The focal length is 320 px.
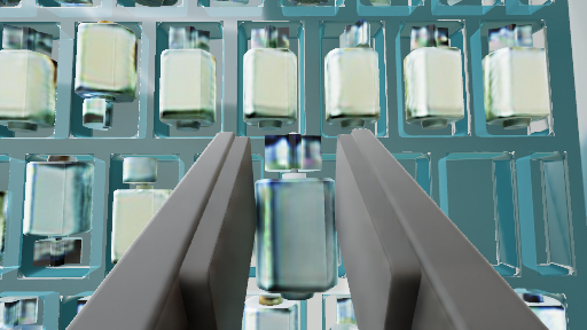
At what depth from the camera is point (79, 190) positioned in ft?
0.38

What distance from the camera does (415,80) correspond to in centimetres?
11.7

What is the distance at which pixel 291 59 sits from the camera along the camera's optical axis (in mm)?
117

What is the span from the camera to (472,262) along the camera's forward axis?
0.03 metres

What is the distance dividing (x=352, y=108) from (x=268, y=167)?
4.8 cm

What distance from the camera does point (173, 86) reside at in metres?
0.11

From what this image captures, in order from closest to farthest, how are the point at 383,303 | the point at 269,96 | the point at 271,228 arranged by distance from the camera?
the point at 383,303 < the point at 271,228 < the point at 269,96

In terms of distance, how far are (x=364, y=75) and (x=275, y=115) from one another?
0.113ft

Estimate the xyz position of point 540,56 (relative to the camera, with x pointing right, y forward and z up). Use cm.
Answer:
(8.8, 11.5, 3.9)

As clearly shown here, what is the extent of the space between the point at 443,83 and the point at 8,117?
6.02 inches

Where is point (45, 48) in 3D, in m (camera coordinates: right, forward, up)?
(-0.097, 0.126, 0.045)

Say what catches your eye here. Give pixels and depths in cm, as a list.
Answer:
- cream rectangular block (272, 107): 11.4 cm
- blue-grey rectangular block (290, 205): 7.3 cm
- silvery blue-grey block (49, 198): 11.1 cm

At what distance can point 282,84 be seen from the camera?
0.375 ft

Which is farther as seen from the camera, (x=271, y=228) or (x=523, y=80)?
(x=523, y=80)

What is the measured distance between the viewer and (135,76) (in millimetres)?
124

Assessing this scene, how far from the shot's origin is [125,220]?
11.0 cm

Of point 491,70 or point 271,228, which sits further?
point 491,70

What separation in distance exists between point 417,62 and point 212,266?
0.11 meters
